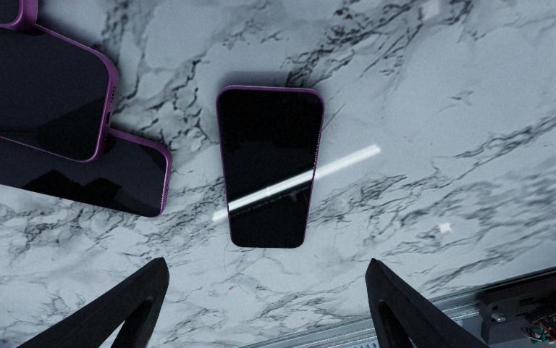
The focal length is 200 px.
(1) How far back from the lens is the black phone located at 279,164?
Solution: 14.7 centimetres
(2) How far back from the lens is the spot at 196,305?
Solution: 25.6 centimetres
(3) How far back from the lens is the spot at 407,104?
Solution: 13.9 centimetres
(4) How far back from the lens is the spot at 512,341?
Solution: 34.5 centimetres
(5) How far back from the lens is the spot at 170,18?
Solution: 11.2 centimetres
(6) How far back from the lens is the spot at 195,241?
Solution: 19.9 centimetres
